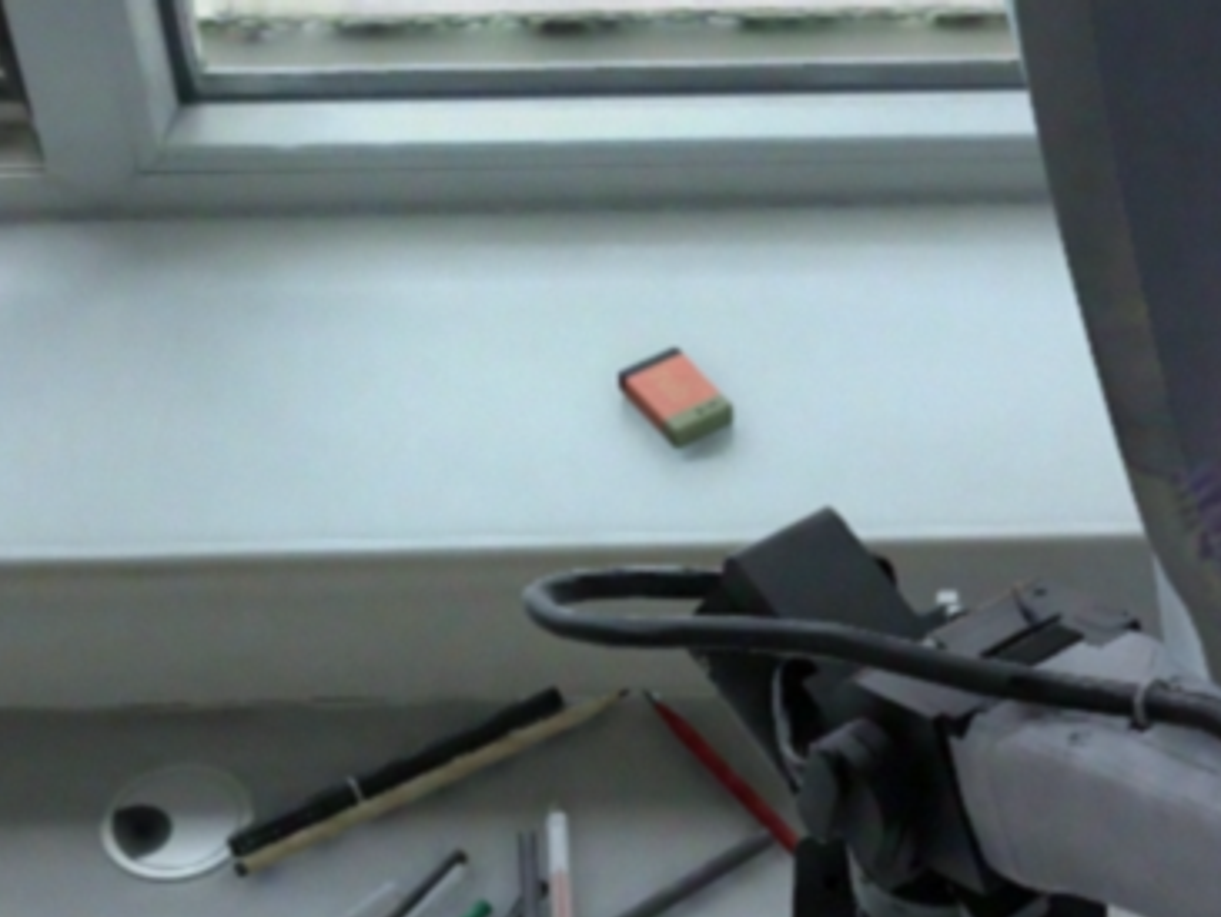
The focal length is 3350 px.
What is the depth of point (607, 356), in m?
1.326
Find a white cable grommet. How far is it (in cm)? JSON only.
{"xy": [209, 808], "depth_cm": 130.8}
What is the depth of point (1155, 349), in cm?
92.5
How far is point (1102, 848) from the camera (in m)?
0.858
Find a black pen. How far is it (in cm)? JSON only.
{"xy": [406, 771], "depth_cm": 131.3}
